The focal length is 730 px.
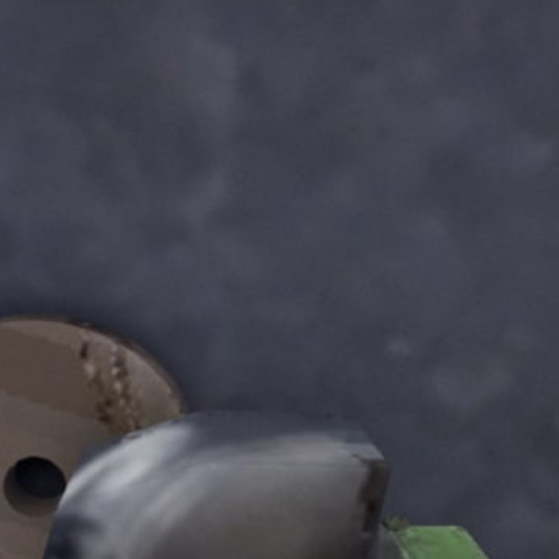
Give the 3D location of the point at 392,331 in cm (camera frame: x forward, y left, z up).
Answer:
(14.8, -2.2, -1.0)

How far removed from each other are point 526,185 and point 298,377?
58 mm

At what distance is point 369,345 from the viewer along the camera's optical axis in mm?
148

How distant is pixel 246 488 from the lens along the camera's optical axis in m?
0.090

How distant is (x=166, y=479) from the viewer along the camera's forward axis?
0.089 m

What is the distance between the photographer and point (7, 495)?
134mm

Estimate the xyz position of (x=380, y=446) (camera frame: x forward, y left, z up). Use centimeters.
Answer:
(15.1, -2.0, -3.4)

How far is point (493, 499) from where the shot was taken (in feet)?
0.507

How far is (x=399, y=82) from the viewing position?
0.471ft

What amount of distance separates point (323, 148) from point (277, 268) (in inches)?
0.97

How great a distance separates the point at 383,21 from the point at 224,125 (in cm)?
3.5

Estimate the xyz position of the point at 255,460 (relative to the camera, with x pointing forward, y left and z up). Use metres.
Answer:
(0.092, 0.003, -0.023)

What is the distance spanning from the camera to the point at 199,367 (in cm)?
14.5

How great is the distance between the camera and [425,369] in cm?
15.0

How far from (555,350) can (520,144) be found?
0.135ft

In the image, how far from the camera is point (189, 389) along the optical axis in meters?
0.145

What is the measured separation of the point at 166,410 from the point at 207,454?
0.144ft
